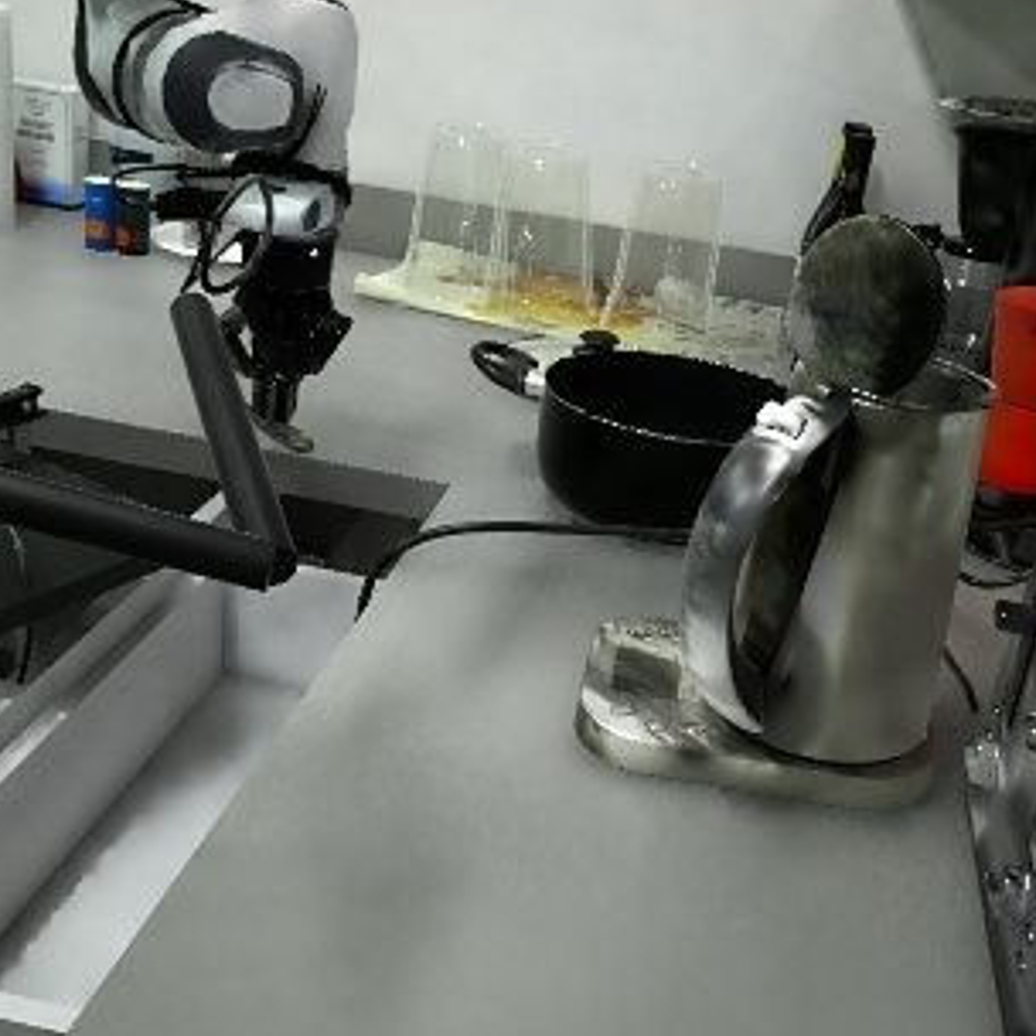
So how long's the steel kettle at pixel <877, 564>?
[1] 12.6 in [2] 8.7 in
Answer: 1
